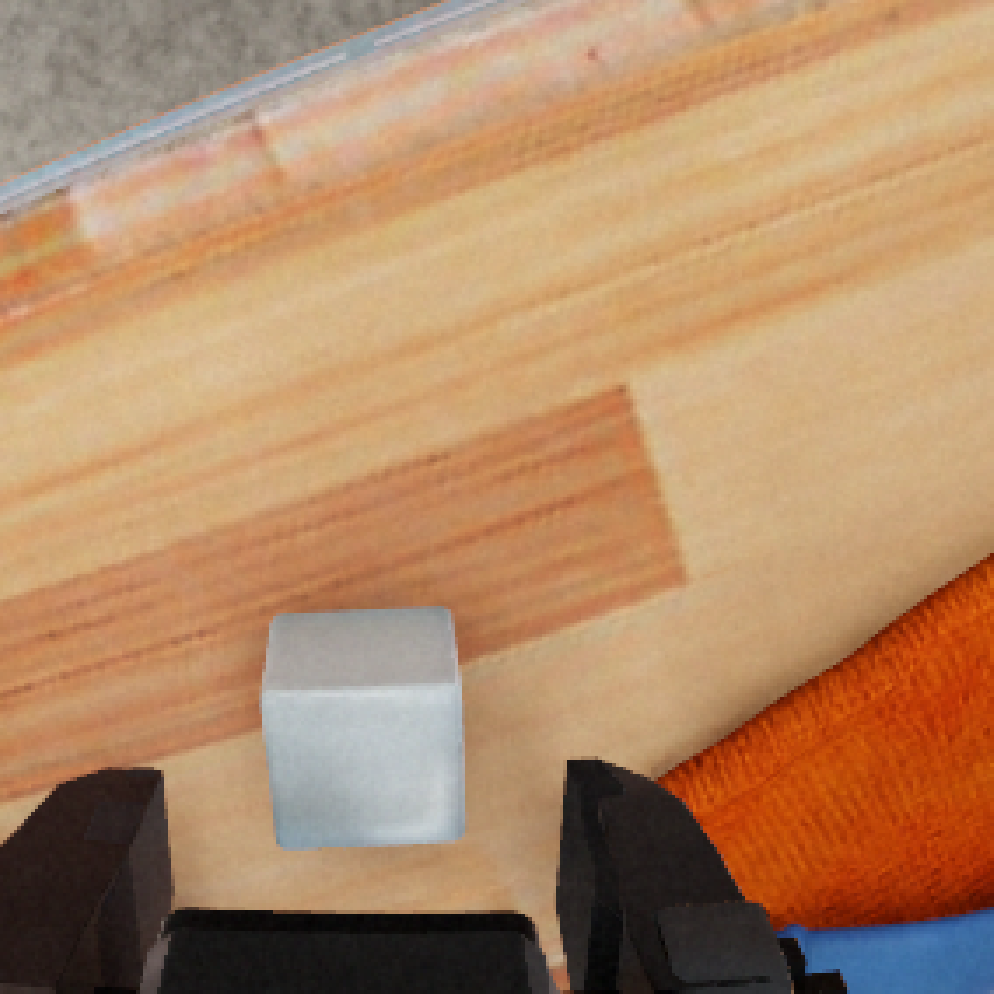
Euclidean the spoon near x=880, y=988–the light grey cube near x=348, y=785: 92 mm
the light grey cube span across: 24 mm
